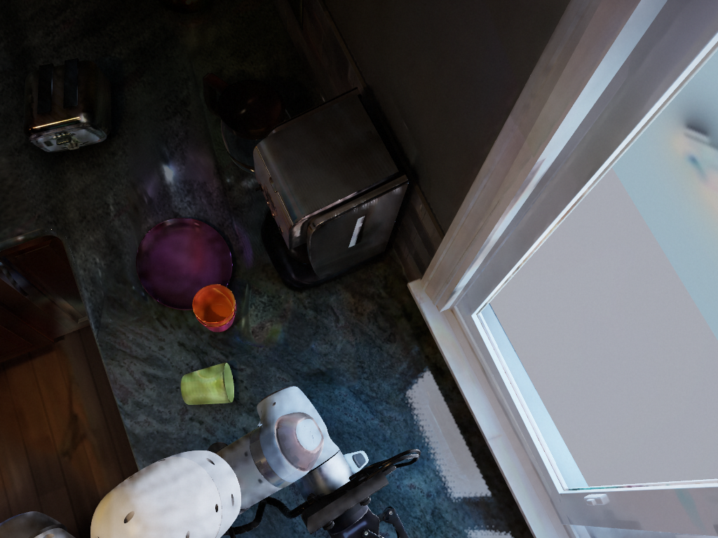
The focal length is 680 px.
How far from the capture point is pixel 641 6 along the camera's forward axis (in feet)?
1.734

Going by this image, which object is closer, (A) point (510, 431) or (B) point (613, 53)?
(B) point (613, 53)

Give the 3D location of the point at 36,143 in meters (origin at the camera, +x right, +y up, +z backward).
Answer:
(-0.631, 0.245, -1.337)

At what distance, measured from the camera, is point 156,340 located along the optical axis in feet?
4.440

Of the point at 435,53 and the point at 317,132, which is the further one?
the point at 317,132

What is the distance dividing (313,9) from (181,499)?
1004 millimetres

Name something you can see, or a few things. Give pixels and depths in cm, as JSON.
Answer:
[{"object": "countertop appliance", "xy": [337, 174], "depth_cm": 110.8}, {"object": "toaster", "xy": [78, 92], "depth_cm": 132.3}, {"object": "purple plate", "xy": [176, 265], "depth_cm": 140.5}, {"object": "green plastic cup", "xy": [214, 383], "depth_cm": 126.2}]

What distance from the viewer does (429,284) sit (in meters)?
1.299

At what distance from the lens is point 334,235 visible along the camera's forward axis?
1.176m

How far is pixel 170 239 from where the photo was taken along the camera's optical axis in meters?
1.422

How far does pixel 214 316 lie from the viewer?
52.90 inches

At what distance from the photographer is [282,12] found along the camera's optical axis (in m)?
1.600

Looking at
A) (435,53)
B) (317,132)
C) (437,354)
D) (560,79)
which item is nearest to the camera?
(560,79)

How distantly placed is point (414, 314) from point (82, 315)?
1095 millimetres

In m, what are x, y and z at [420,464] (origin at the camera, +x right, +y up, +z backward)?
(0.118, -0.376, -1.314)

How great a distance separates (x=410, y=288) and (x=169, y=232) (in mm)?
517

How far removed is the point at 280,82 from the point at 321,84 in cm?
11.8

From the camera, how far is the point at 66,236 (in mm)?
1410
